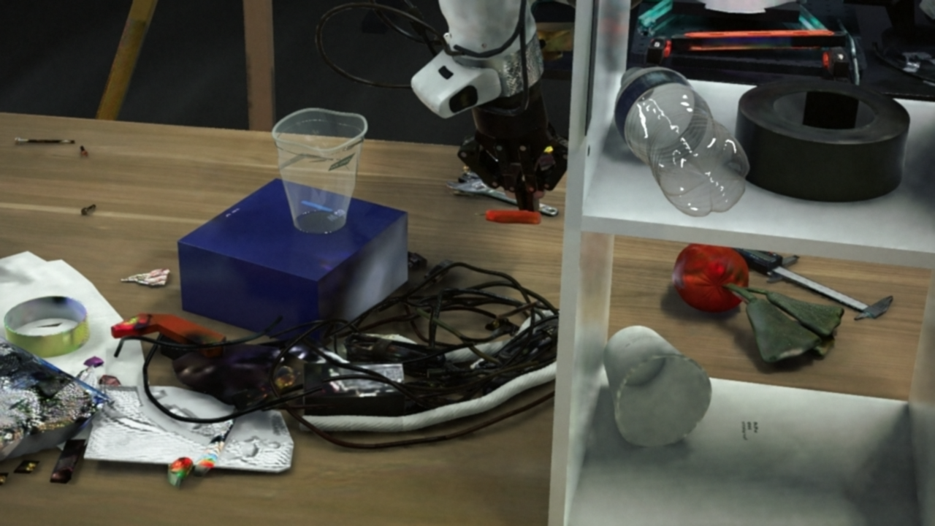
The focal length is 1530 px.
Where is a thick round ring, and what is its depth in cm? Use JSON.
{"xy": [869, 126], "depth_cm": 113.0}
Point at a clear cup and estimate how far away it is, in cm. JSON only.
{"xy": [314, 196], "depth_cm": 156.6}
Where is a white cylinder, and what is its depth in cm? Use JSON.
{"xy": [650, 394], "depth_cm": 143.8}
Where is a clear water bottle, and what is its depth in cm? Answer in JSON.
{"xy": [695, 166], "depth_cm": 106.9}
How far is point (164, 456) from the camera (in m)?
1.35
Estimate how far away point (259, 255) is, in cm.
154.1
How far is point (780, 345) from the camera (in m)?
1.52
